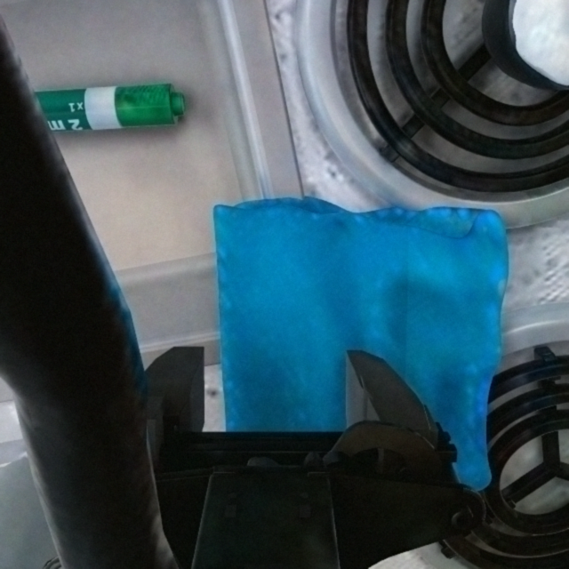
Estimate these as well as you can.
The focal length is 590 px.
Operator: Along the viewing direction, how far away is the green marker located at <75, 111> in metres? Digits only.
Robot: 0.25
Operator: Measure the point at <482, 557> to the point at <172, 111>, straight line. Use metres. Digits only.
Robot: 0.22
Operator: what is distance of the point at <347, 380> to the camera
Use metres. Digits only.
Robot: 0.20
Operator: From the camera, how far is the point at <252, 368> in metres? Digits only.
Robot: 0.22
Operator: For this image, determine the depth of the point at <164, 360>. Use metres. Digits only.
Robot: 0.19
